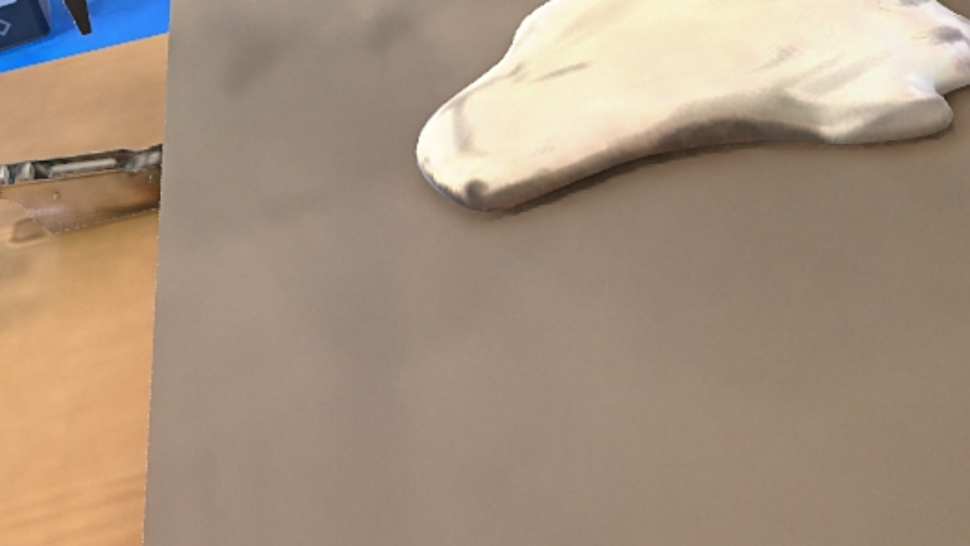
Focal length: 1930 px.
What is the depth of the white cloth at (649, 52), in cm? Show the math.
Real size ≈ 17.1 cm
Edge pixels: (472, 83), (938, 2)
Size in the image = sqrt((938 - 472)^2 + (83 - 2)^2) = 473 px
Distance from the camera = focal length * real size / size in the image = 1930 * 17.1 / 473 = 69.8 cm
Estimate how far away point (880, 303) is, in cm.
60.3
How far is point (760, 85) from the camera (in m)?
0.681
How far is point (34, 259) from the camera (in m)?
0.787
